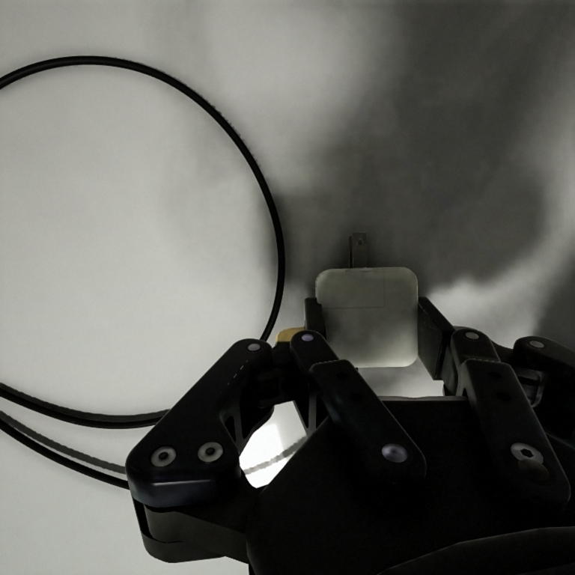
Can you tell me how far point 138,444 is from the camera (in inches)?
3.08

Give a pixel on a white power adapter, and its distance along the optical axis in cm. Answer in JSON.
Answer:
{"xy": [363, 326], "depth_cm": 15.3}

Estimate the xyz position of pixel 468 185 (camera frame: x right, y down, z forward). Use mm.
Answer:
(90, -51, 173)

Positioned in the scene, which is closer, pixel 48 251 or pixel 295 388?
pixel 295 388

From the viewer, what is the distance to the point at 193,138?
17.7 centimetres

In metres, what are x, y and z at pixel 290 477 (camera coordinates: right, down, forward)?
(0.001, 0.039, 0.072)

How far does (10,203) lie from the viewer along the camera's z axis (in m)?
0.184

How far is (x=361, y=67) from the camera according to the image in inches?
6.68

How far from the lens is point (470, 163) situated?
0.564 feet

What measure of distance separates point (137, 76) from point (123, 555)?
0.263 meters

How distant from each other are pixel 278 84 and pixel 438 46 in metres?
0.078

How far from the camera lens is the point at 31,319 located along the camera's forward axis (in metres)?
0.190

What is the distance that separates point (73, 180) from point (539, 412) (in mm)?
228

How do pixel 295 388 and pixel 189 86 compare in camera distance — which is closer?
pixel 295 388

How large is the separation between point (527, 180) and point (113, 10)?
221 mm

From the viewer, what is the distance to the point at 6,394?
19.1cm

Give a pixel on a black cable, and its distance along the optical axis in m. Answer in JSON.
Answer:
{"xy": [103, 60], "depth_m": 0.172}

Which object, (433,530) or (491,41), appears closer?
(433,530)

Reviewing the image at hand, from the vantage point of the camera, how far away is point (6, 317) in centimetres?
19.1
